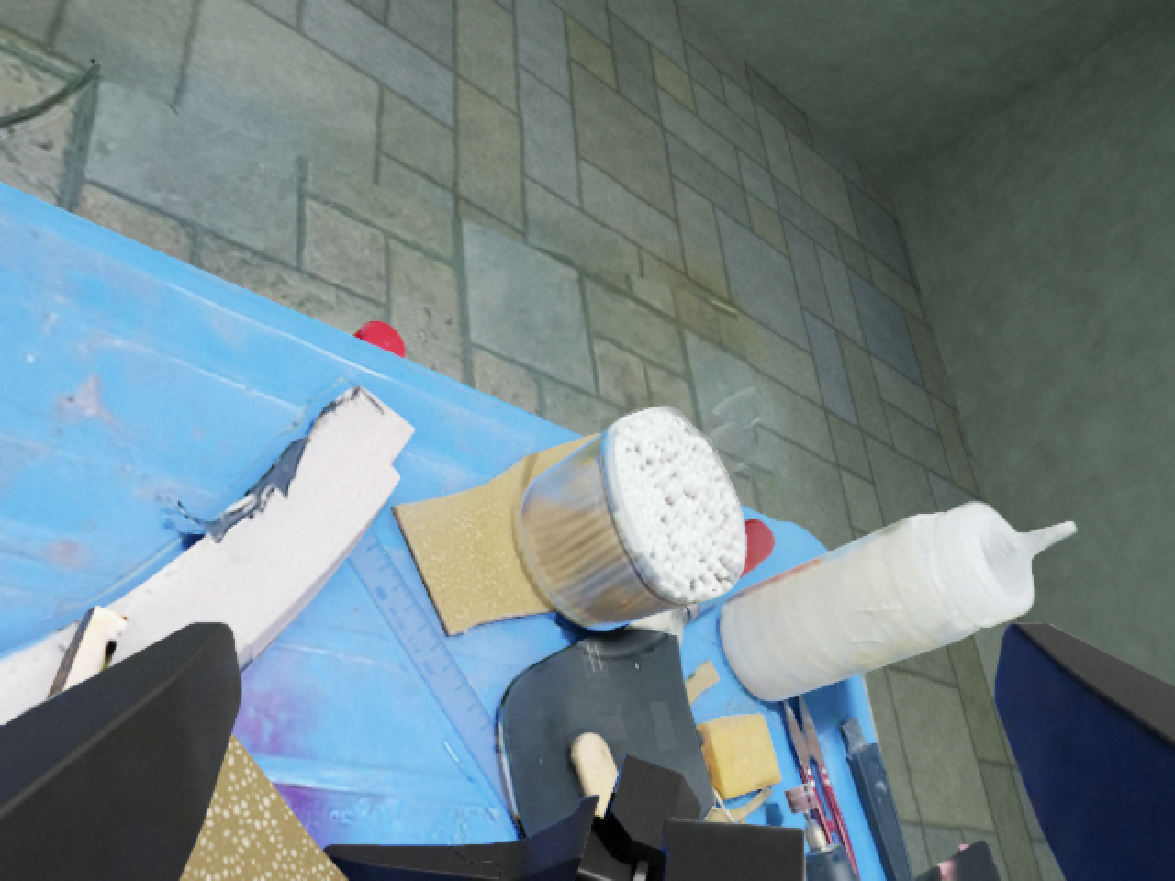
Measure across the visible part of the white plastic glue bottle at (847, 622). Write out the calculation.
Real size ≈ 6.6 cm
Edge pixels: (824, 554), (864, 672)
Size in pixels = √((864 - 824)² + (672 - 554)²) = 125 px
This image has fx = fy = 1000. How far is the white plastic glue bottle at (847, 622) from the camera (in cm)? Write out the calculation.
Depth = focal length × real size / size in pixels = 1000 × 6.6 / 125 = 52.8 cm
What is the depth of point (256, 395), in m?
0.41
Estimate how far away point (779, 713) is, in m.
0.58
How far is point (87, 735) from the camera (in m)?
0.08
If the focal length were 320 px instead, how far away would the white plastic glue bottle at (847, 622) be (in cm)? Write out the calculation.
Depth = focal length × real size / size in pixels = 320 × 6.6 / 125 = 16.9 cm
